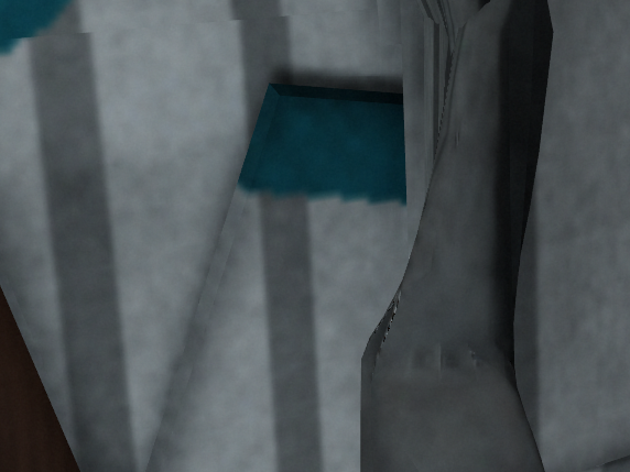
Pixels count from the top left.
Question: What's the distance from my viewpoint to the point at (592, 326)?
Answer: 180 millimeters.

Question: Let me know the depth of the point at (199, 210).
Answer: 176 millimeters.

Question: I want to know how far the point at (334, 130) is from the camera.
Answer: 174 millimeters.

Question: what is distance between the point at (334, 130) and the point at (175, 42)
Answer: 24 millimeters.

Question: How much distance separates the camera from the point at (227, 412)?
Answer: 181 millimeters.

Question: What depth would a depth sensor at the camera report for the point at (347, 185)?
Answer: 177 millimeters.

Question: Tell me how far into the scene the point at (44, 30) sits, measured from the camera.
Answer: 164 millimeters.

